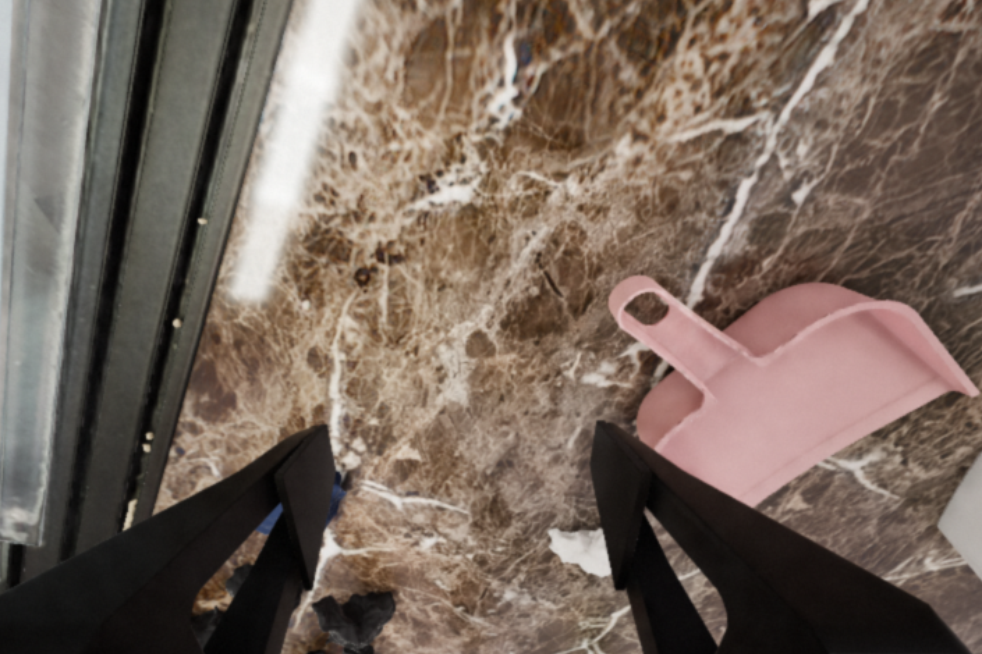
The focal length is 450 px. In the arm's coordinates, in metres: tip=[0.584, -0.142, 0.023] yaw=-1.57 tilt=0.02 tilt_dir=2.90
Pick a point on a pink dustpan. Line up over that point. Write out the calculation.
Pink dustpan: at (790, 368)
Going straight down, the gripper lands at: (465, 293)
Error right in the image ≈ 0.169 m
Error up in the image ≈ -0.042 m
Image right, in the arm's axes = (cos(yaw), sin(yaw)) = (cos(-1.57), sin(-1.57)) = (0.001, -1.000)
Image up, in the arm's axes = (-sin(yaw), cos(yaw)) = (1.000, 0.001)
Move = error right × image right + error up × image up = 0.169 × (0.001, -1.000) + (-0.042) × (1.000, 0.001) = (-0.042, -0.169) m
Goal = tip + move = (0.584, -0.142) + (-0.042, -0.169) = (0.542, -0.311) m
Length of the move = √((-0.042)² + (-0.169)²) = 0.174 m
Already lined up (within 0.02 m)? 0.174 ≥ 0.02, so no
